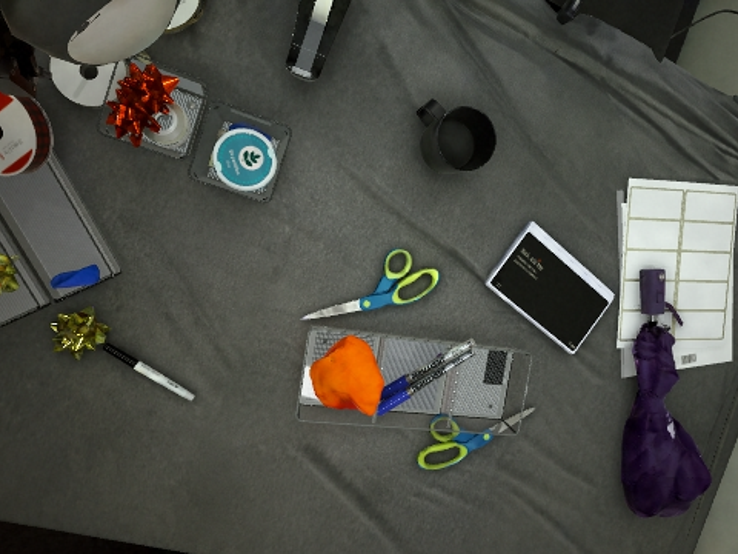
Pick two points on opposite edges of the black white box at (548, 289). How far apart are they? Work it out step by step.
Physical size ≈ 12.2 cm
Opposite edges: (526, 318), (574, 258)
Size in pixels = √((574 − 526)² + (318 − 258)²) = 77 px
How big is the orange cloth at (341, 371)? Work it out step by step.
Physical size ≈ 10.2 cm
Opposite edges: (310, 365), (382, 379)
Size in pixels = √((382 − 310)² + (379 − 365)²) = 73 px
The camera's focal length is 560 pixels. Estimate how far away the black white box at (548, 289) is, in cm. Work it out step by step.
Distance = focal length × physical size / size in pixels = 560 × 12.2 / 77 = 88.7 cm
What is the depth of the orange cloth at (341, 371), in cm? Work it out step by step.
Distance = focal length × physical size / size in pixels = 560 × 10.2 / 73 = 78.2 cm
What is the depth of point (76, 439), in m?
0.736
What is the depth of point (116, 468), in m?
0.753
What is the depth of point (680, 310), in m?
0.955
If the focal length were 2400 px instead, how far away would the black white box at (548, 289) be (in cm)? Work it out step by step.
Distance = focal length × physical size / size in pixels = 2400 × 12.2 / 77 = 380.3 cm
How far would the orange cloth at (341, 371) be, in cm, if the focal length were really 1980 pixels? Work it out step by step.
Distance = focal length × physical size / size in pixels = 1980 × 10.2 / 73 = 276.7 cm
